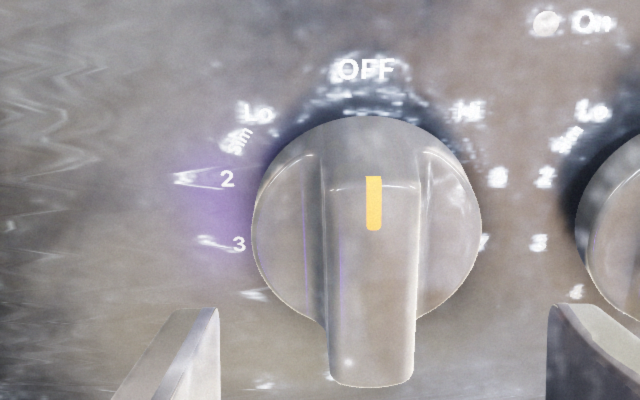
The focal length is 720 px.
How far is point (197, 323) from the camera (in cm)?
8.6
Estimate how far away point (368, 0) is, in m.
0.145
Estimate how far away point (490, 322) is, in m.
0.187
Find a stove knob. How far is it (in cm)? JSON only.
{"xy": [351, 240], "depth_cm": 13.2}
